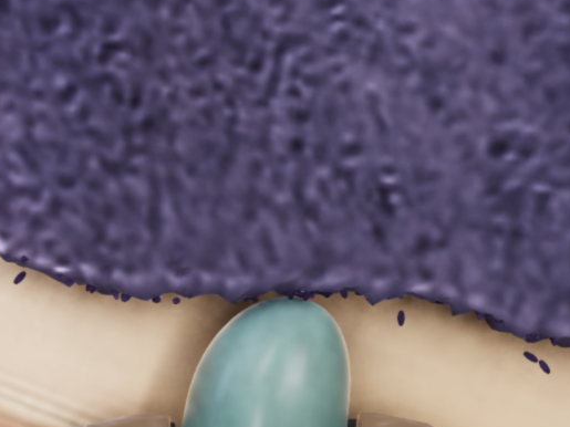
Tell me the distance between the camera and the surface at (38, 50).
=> 167 mm
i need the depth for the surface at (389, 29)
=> 168 mm
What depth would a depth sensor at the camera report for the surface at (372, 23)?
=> 168 mm
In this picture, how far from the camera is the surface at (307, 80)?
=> 169 mm
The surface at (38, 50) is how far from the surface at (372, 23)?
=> 43 mm
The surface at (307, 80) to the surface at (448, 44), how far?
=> 18 mm
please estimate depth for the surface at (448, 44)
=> 169 mm
